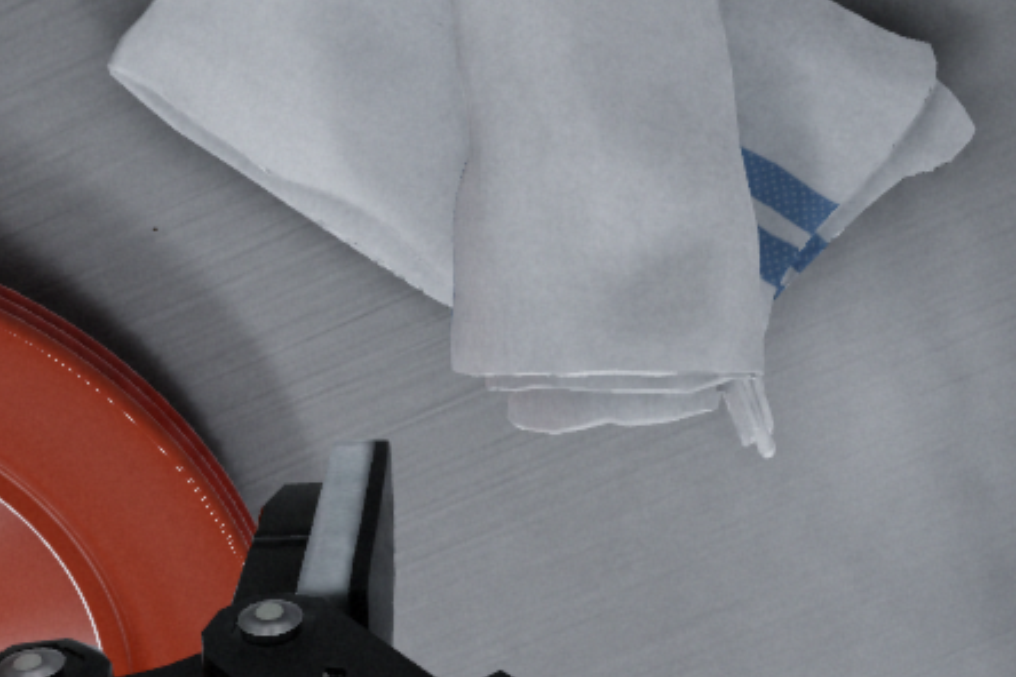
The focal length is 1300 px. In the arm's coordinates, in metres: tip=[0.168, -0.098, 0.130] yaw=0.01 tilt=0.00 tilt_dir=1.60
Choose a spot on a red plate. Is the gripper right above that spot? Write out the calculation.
Red plate: at (106, 369)
Spot straight below the gripper: (647, 280)
Offset right in the picture: about -0.122 m
Offset up in the picture: about -0.047 m
Picture right, in the arm's axes = (cos(yaw), sin(yaw)) = (cos(0.01), sin(0.01)) = (1.000, 0.010)
Picture up, in the arm's axes = (-sin(yaw), cos(yaw)) = (-0.010, 1.000)
Move = offset right * picture right + offset up * picture up = -0.122 * (1.000, 0.010) + (-0.047) * (-0.010, 1.000) = (-0.122, -0.048) m
Target = tip + move = (0.168, -0.098) + (-0.122, -0.048) = (0.046, -0.146) m
Distance to move = sqrt((-0.122)^2 + (-0.048)^2) = 0.131 m
Lined up (within 0.02 m)? 0.131 >= 0.02, so no
